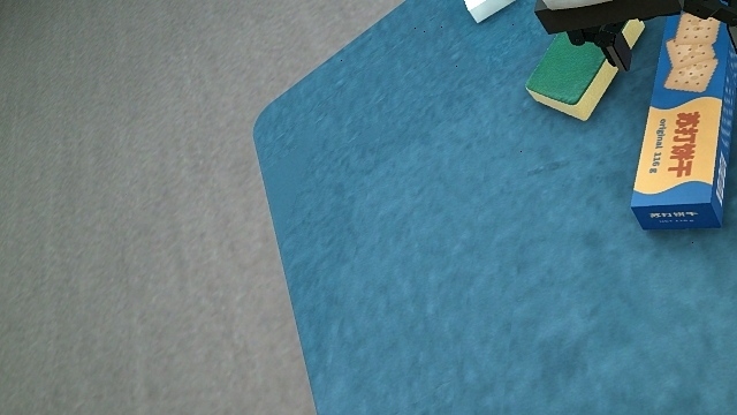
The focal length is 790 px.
Of point <669, 167> and point <453, 172>, the camera is closer to point <669, 167>.
From the lens, point <478, 90> is about 87.1 cm away.
The depth of point <308, 321> is 83.9 cm.
The distance from the camera to point <586, 97> is 75.5 cm.
Comparing how far point <663, 351> and point <286, 128> are from the camera, the nearer is point <663, 351>.
The real-world distance between point <478, 90> and point <308, 321> is approximately 31.4 cm.
The straight-line distance between point <586, 97> and point <663, 351> is 26.1 cm.
